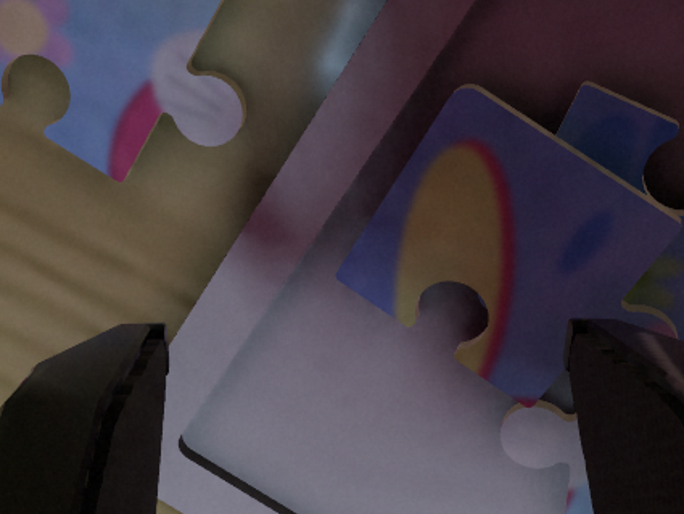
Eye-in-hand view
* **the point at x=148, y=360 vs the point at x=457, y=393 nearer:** point at x=148, y=360
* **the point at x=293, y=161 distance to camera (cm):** 13.1
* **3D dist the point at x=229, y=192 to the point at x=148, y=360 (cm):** 5.0
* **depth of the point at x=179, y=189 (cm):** 14.1
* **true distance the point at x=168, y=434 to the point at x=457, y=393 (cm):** 4.2
